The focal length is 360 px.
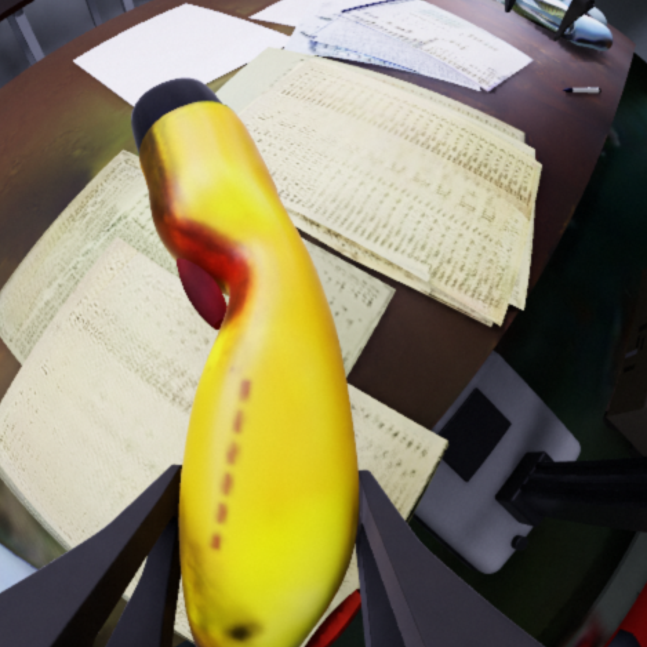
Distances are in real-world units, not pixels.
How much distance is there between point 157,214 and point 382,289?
163 millimetres

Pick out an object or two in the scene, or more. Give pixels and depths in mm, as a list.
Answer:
- cream form sheet [91,221]: 238 mm
- white printed sheet [443,29]: 381 mm

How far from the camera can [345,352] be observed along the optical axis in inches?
8.66

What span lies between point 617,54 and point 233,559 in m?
1.191

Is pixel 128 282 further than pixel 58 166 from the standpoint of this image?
No

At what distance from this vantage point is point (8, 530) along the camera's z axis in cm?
15.7

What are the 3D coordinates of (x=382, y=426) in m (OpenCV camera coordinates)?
(0.035, 0.061, 0.204)

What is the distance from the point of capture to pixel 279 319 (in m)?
0.090

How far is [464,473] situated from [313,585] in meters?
0.861

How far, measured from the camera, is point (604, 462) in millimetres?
502

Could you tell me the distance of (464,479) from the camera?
78.7 cm

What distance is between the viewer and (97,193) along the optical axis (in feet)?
0.810

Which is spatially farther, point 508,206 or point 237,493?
point 508,206

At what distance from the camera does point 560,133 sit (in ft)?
1.063

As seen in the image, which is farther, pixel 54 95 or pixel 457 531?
pixel 457 531

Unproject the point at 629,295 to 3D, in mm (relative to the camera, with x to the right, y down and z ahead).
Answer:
(1447, -94, 1244)

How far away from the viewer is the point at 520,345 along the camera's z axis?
1127 mm

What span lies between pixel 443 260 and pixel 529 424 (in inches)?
32.95
